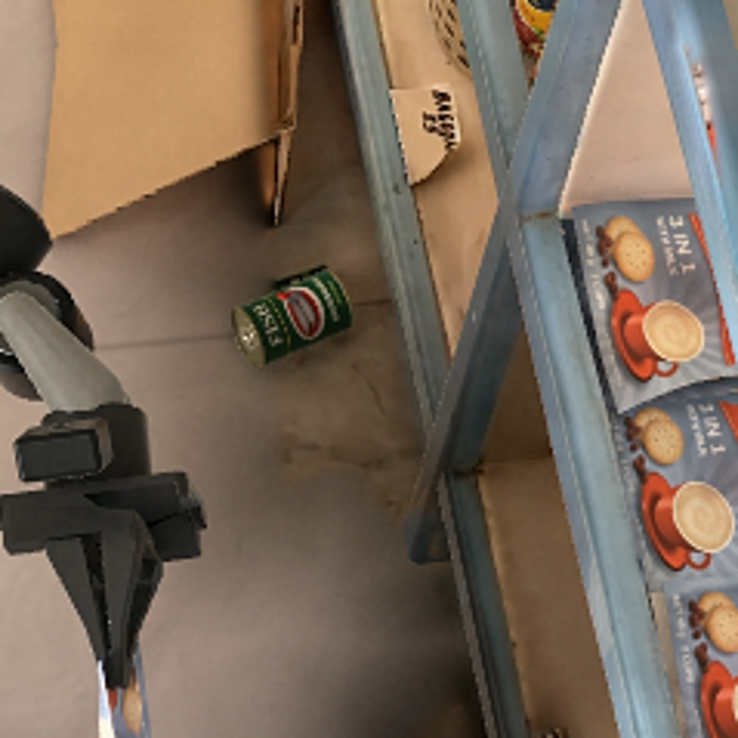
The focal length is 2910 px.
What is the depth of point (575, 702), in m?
2.099
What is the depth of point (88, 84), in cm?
242.4
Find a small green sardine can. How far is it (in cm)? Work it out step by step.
Location: (310, 313)
Edge pixels: (238, 342), (348, 295)
Span in pixels = √((348 - 238)² + (342 - 295)²) = 120 px
Actual span ≈ 9.9 cm
Distance = focal length · actual span / span in pixels = 2910 · 9.9 / 120 = 240.1 cm
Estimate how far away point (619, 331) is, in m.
1.815
